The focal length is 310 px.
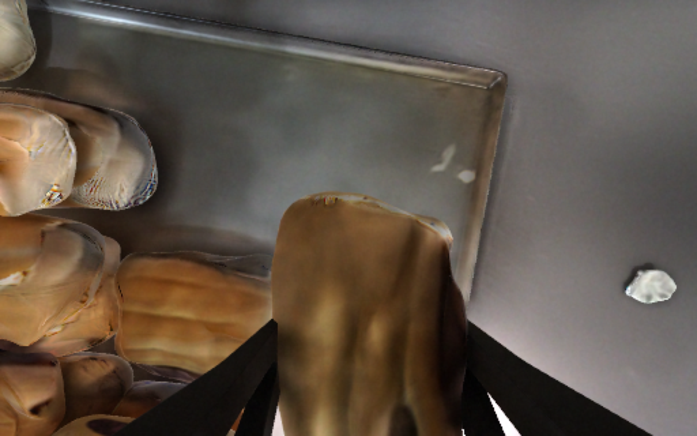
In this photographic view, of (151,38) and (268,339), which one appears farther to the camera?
(151,38)

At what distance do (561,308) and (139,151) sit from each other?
308 millimetres

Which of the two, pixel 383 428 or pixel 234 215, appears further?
pixel 234 215

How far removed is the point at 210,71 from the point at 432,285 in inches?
8.81

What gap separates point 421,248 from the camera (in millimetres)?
97

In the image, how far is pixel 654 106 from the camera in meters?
0.22

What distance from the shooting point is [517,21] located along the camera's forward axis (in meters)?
0.23

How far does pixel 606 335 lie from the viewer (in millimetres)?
219

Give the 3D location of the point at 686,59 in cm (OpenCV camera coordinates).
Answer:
(24.2, -11.4, 22.2)

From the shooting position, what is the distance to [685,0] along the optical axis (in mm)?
223

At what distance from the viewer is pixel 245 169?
0.23 m

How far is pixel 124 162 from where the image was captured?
0.656 ft

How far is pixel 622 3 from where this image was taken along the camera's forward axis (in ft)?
0.73

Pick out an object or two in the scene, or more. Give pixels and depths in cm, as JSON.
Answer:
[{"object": "white scrap", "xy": [663, 288], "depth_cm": 21.4}, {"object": "filled bun", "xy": [72, 334], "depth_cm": 18.3}]

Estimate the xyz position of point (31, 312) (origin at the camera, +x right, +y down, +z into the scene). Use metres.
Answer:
(-0.169, 0.050, 0.165)

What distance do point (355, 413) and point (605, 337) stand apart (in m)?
0.22

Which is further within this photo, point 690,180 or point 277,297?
point 690,180

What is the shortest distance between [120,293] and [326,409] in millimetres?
169
